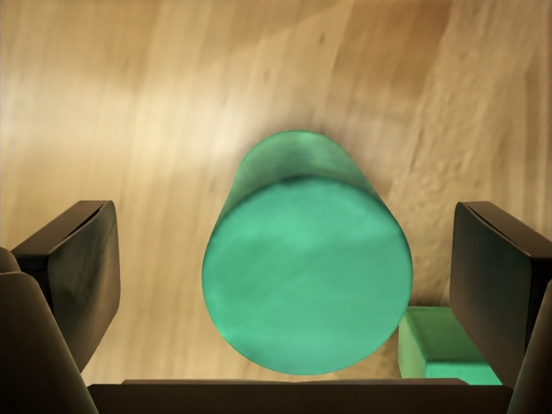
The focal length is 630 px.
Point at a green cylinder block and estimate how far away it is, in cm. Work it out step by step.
Position in the image: (306, 238)
Endpoints: (217, 220), (409, 298)
Apparent size = √((409 - 217)² + (298 - 220)²) = 207 px
True size ≈ 3.7 cm
Distance = focal length · true size / apparent size = 630 · 3.7 / 207 = 11.3 cm
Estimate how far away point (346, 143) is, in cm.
18.3
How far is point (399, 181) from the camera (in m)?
0.186
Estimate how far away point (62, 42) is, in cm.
17.6
